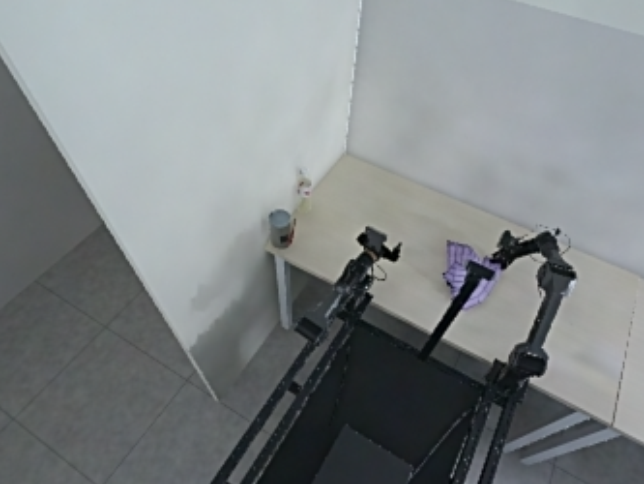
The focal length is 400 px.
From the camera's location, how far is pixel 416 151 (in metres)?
1.823

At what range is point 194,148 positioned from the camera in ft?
3.430

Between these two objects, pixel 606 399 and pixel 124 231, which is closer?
pixel 124 231

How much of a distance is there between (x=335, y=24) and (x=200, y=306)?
1.077 meters

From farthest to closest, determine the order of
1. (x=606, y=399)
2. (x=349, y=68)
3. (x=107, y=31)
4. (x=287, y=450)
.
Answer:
(x=349, y=68) > (x=606, y=399) > (x=287, y=450) > (x=107, y=31)

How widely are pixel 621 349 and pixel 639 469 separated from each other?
0.952m

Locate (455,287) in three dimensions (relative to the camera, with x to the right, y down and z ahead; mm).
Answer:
(511, 188, 1529)

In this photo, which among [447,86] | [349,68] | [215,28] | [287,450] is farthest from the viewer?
[349,68]

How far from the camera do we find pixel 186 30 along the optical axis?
0.886 meters

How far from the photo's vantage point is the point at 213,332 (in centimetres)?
156.9

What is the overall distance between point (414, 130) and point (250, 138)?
80.6 cm

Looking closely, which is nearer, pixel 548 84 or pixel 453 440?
pixel 453 440

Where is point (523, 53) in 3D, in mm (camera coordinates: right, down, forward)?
(644, -591, 1373)

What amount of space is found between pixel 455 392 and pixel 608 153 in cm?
97.2

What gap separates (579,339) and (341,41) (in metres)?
1.395

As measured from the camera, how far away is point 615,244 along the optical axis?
5.297 feet

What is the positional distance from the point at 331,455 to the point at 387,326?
4.135ft

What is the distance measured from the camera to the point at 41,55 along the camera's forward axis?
0.649 meters

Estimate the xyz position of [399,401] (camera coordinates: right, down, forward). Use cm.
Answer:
(25.3, 53.7, 126.2)

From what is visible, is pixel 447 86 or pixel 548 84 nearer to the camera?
pixel 548 84

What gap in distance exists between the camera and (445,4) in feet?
4.605

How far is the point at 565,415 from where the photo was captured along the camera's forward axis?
1.413 metres

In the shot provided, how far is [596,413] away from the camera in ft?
4.172
